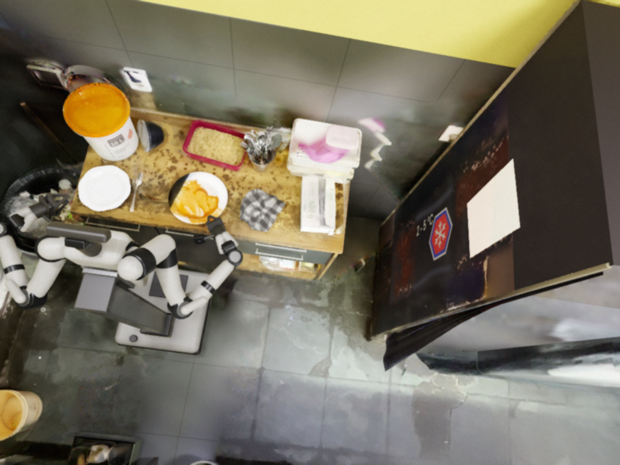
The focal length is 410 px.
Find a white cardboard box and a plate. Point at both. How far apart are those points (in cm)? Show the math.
White cardboard box: pixel (315, 209), depth ≈ 187.8 cm
Plate: pixel (204, 186), depth ≈ 191.7 cm
Gap across the image ≈ 52.5 cm
Depth gap = 191.7 - 187.8 = 3.9 cm
Straight-line distance = √(gap across the image² + depth gap²) = √(52.5² + 3.9²) = 52.6 cm
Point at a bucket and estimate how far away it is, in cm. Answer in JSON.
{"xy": [88, 112], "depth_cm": 165.9}
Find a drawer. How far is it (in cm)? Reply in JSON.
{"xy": [258, 252], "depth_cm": 207.1}
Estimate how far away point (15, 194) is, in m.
2.144
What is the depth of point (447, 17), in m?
1.295
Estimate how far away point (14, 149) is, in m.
2.158
